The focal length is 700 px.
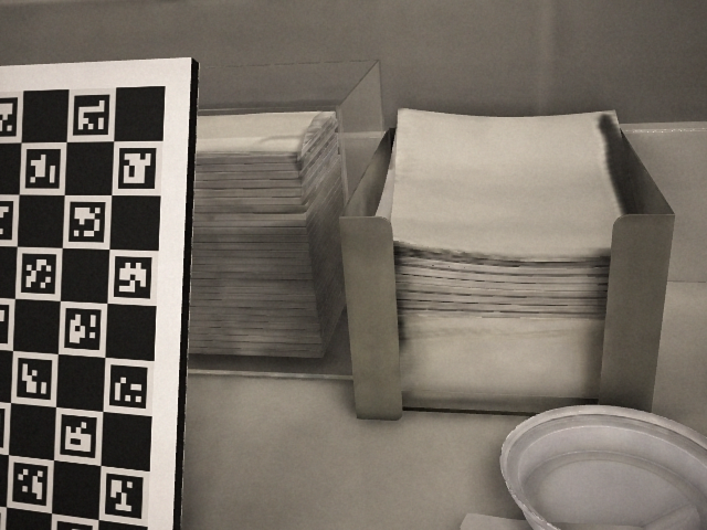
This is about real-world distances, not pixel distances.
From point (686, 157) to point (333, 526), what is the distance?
311 millimetres

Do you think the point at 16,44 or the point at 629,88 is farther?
the point at 16,44

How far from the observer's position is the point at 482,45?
1.470 feet

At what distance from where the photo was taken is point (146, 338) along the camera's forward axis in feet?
0.856

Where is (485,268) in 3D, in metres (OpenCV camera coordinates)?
(0.060, 0.002, 0.322)

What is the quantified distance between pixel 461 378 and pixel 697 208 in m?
0.207

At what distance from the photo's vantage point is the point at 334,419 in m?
0.361

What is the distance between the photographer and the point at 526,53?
1.461 ft

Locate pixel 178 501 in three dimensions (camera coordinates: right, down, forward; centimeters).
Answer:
(-6.5, 8.8, 26.1)

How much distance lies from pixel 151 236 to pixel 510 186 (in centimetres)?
20.3

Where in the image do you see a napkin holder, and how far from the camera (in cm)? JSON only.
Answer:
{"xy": [622, 343], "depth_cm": 31.5}

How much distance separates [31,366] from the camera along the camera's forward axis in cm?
27.3

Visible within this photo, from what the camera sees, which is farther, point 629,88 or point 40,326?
point 629,88

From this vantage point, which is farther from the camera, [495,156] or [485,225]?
[495,156]

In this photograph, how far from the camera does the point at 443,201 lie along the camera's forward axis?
0.372 meters

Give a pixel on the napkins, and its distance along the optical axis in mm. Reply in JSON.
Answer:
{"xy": [563, 179], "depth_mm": 377}

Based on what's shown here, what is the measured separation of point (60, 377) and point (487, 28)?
326mm

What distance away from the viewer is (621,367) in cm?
32.0

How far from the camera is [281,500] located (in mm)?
310
